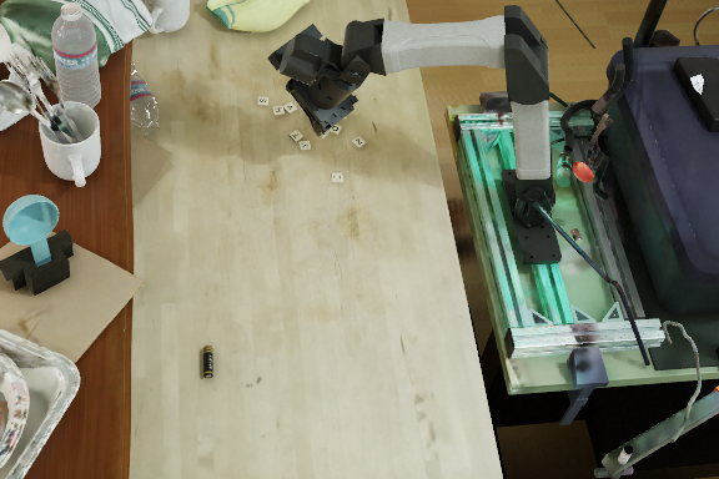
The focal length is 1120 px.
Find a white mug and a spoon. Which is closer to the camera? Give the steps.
White mug: pixel (174, 5), depth ≈ 202.1 cm
Spoon: pixel (18, 95), depth ≈ 156.9 cm
Compare the depths: 156.9 < 202.1
Answer: spoon
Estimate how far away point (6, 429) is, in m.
1.38
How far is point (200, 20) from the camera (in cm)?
212.2
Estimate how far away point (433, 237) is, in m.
1.90
